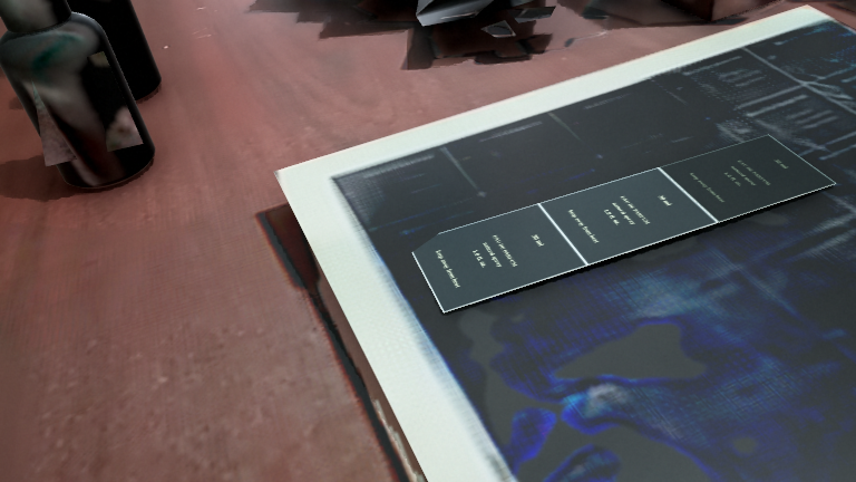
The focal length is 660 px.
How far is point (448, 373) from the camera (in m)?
0.158
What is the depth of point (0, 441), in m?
0.163
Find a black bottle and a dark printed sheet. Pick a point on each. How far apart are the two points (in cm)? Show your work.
Black bottle: at (64, 87), depth ≈ 22.2 cm
Dark printed sheet: at (665, 213), depth ≈ 19.2 cm
Difference in the image plane ≈ 19.6 cm
Depth difference = 22.2 - 19.2 = 3.0 cm
Straight-line distance = √(difference in the image plane² + depth difference²) = √(19.6² + 3.0²) = 19.8 cm
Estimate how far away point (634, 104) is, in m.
0.234
